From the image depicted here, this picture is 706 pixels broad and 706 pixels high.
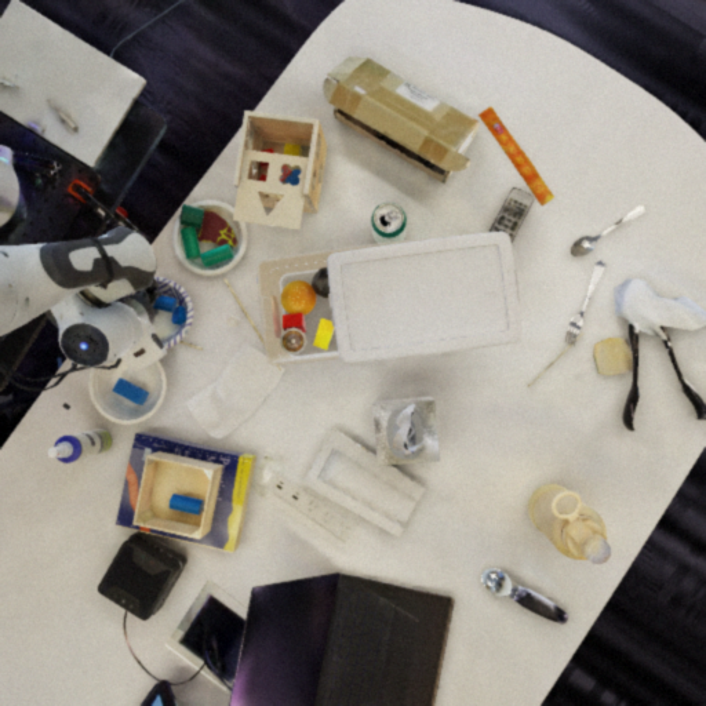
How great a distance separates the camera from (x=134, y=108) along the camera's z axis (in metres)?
1.172

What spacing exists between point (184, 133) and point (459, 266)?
1.316 meters

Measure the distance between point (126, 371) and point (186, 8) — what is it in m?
1.404

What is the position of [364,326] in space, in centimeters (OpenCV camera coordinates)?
(2.1, -4.8, 116.0)

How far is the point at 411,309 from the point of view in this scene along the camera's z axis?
1.158 meters

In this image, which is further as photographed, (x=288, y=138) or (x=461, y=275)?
(x=288, y=138)

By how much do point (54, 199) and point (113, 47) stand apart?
1.213m

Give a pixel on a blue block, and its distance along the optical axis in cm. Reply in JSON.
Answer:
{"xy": [135, 396], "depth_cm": 127.4}

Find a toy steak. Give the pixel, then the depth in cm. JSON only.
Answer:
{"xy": [210, 224], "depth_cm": 129.5}

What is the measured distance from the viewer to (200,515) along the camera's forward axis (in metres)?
1.248

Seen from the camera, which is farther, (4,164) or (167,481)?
(167,481)

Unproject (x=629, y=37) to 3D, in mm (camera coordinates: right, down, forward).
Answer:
(858, -978, 2000)

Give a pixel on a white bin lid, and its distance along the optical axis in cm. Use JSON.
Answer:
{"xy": [366, 283], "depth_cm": 115.8}

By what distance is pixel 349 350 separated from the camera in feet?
3.800

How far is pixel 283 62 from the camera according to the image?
2073 mm

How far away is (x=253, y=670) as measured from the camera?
1126 millimetres

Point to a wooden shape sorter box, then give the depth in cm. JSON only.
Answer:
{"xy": [272, 131], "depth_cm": 123.2}

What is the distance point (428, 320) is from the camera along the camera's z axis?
1.158 m

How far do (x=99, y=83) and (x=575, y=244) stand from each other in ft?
3.073

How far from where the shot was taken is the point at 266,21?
208.0cm

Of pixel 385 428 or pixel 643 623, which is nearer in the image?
pixel 385 428

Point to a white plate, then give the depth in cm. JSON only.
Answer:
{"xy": [219, 268], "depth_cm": 129.0}
